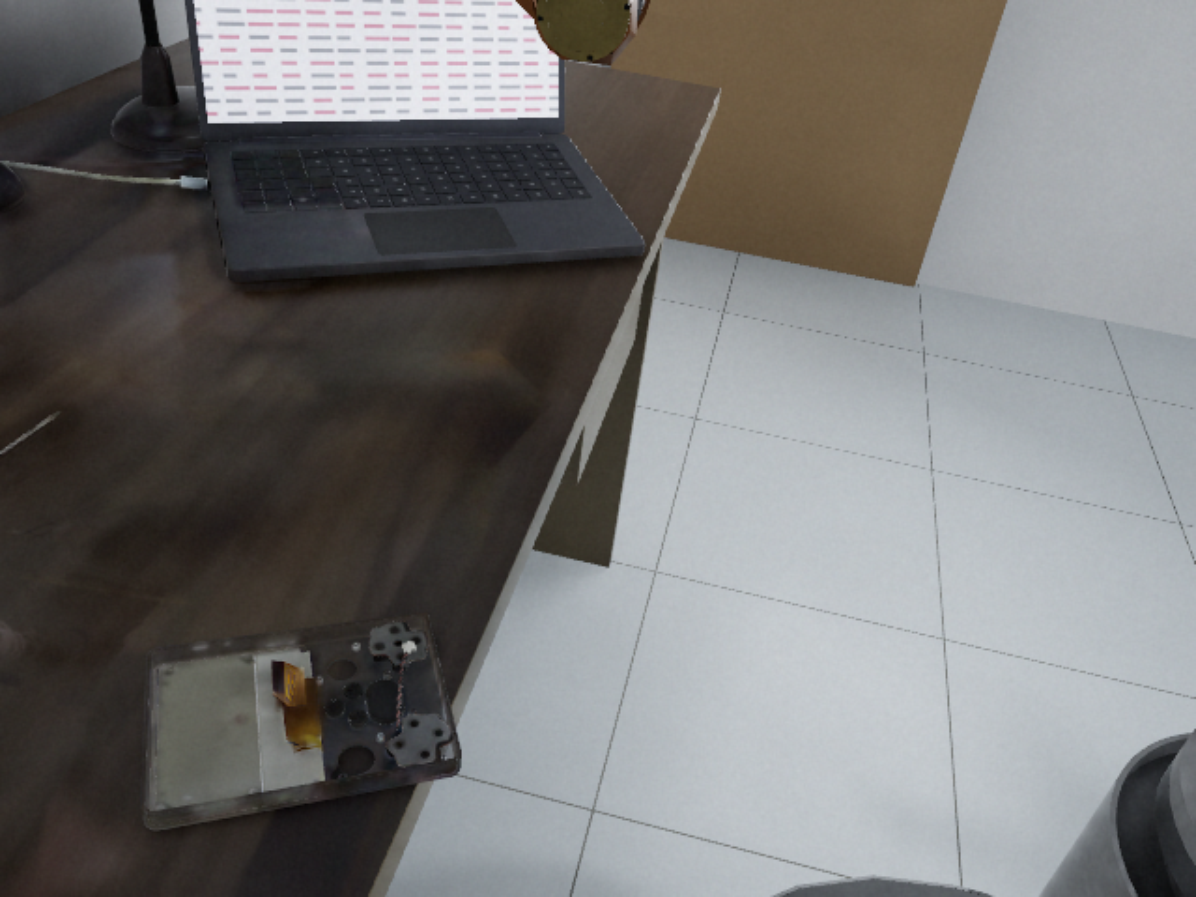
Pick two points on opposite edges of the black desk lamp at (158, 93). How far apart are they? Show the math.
Actual size ~ 10.5 cm
Edge pixels: (158, 29), (158, 152)
Size in the image = 152 - 29 = 123 px
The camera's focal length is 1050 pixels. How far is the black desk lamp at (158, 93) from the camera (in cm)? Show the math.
Distance = focal length * actual size / size in the image = 1050 * 10.5 / 123 = 89.6 cm
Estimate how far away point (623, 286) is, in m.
0.800
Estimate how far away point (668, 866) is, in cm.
124.0
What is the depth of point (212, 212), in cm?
82.3
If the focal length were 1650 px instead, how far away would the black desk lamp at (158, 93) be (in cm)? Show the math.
Distance = focal length * actual size / size in the image = 1650 * 10.5 / 123 = 140.9 cm
